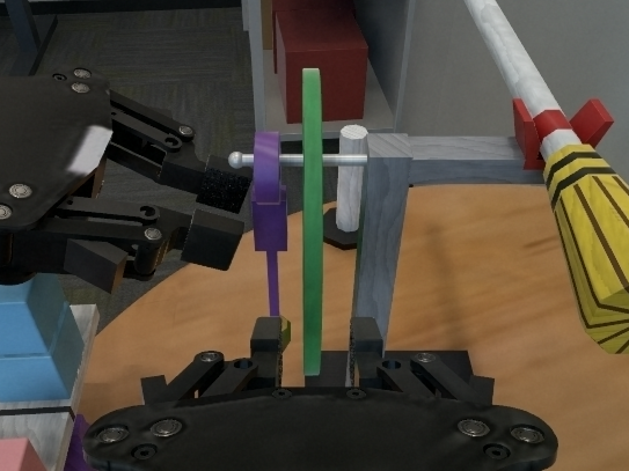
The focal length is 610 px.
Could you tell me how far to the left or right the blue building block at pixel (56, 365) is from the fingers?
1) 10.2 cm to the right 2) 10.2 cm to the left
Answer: 2) 10.2 cm to the left
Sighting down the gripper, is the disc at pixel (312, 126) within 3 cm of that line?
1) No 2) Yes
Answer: 1) No
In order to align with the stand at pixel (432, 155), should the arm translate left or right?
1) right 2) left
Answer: 1) right
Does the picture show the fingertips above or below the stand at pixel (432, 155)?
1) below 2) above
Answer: 1) below
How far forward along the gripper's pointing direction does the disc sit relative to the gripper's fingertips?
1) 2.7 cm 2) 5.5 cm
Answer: 1) 2.7 cm
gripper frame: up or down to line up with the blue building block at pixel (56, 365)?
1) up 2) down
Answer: 2) down
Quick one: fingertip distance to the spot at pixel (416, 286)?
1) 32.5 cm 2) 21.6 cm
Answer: 2) 21.6 cm
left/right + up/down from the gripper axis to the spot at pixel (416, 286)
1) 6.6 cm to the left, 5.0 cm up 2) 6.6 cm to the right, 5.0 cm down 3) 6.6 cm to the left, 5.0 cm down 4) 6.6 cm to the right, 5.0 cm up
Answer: 2) 6.6 cm to the right, 5.0 cm down
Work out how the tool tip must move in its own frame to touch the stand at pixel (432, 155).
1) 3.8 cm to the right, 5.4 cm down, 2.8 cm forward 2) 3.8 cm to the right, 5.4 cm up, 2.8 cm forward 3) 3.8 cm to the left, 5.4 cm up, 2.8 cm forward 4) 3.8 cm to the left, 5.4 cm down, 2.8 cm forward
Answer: 2) 3.8 cm to the right, 5.4 cm up, 2.8 cm forward
